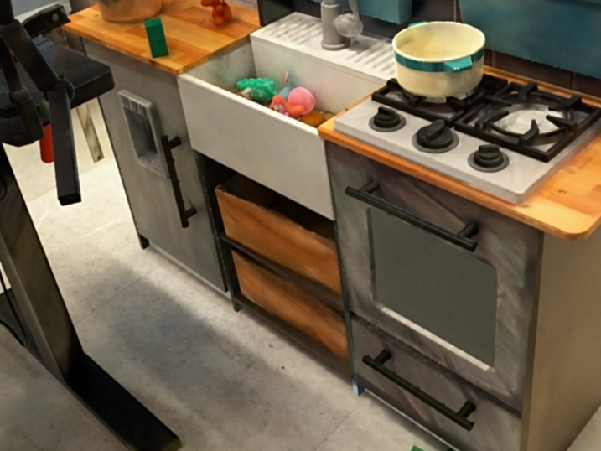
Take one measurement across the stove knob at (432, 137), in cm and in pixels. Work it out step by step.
Physical size ≈ 4.6 cm
Opposite edges: (419, 144), (450, 129)
Apparent size = √((450 - 419)² + (144 - 129)²) = 34 px
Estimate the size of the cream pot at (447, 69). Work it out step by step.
Physical size ≈ 11.7 cm
Opposite edges: (394, 59), (483, 59)
Apparent size = 483 - 394 = 89 px
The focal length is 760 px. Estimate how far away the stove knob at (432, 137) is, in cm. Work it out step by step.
Depth = focal length × physical size / apparent size = 760 × 4.6 / 34 = 102.8 cm
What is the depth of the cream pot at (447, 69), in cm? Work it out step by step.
Depth = focal length × physical size / apparent size = 760 × 11.7 / 89 = 99.9 cm
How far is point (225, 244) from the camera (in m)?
1.491
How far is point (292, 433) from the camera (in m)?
1.320
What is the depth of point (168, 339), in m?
1.540
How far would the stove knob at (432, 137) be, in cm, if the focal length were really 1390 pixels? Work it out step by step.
Depth = focal length × physical size / apparent size = 1390 × 4.6 / 34 = 188.1 cm
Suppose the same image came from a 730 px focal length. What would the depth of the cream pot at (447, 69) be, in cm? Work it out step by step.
Depth = focal length × physical size / apparent size = 730 × 11.7 / 89 = 96.0 cm
